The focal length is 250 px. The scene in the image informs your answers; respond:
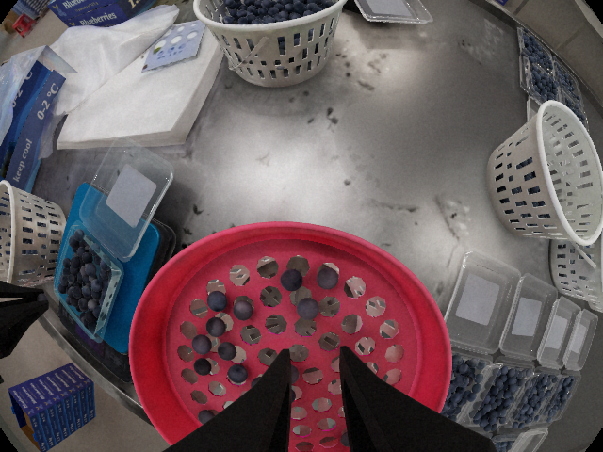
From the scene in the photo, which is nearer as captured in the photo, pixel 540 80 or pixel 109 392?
pixel 109 392

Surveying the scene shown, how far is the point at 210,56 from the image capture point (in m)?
0.291

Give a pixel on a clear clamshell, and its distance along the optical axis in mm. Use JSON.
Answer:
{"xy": [126, 219], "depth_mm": 244}

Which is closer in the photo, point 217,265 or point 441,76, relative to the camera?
point 217,265

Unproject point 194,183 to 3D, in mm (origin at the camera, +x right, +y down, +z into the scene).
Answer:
(-134, -54, 292)

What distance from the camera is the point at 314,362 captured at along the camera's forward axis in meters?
0.144

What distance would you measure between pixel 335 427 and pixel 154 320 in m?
0.146

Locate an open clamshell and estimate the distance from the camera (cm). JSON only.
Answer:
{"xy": [495, 298], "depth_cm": 26.2}

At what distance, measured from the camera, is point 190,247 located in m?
0.116

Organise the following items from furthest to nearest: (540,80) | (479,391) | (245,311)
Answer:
(540,80) → (479,391) → (245,311)

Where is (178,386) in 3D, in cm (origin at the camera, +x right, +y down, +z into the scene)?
(-9.1, 11.9, 14.3)

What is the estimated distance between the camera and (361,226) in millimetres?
279

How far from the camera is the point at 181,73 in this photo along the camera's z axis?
0.950 ft

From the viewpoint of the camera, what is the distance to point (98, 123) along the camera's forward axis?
0.904ft

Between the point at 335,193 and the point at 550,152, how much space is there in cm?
35.5

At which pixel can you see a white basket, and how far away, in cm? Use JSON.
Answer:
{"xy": [552, 203], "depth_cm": 16.1}

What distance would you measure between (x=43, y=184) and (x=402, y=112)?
0.654 metres

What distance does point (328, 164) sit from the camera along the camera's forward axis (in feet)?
0.944

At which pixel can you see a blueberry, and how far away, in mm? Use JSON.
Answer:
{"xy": [311, 308], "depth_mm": 135}

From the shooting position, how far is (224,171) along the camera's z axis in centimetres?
29.2

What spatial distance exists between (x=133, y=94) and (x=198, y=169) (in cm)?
18.0
